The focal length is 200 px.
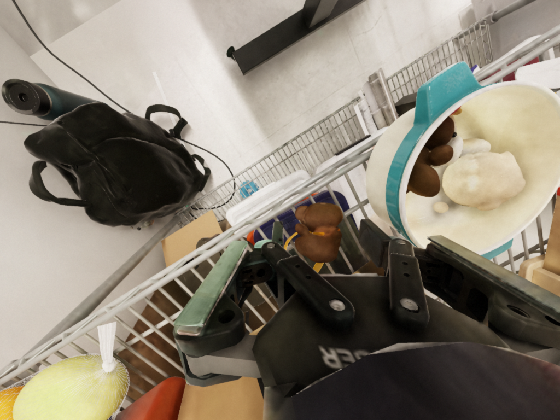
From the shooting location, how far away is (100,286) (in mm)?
387

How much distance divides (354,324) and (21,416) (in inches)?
11.87

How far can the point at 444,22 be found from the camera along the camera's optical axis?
79.9 centimetres

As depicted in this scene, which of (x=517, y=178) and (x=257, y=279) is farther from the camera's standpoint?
(x=517, y=178)

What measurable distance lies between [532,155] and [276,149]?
648 mm

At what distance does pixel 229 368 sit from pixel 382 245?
0.107 m

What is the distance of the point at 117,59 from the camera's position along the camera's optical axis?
0.717m

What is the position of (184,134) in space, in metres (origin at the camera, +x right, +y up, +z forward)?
(-0.395, 0.310, 0.818)

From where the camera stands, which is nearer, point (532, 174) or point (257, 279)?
point (257, 279)

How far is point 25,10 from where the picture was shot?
0.650 meters

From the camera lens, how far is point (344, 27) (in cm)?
76.5

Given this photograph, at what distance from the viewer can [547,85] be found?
7.11 inches

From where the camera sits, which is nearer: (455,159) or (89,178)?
(455,159)

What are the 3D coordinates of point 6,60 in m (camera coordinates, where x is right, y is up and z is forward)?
(-0.820, 0.447, 0.596)

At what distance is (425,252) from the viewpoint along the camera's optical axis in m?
0.118

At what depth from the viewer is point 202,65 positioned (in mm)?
751

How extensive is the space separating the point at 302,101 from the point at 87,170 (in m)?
0.750

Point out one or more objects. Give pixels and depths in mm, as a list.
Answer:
- brown plush toy (318,240): 171 mm
- pale beige toy (476,174): 167 mm
- yellow egg-shaped toy (62,390): 179 mm
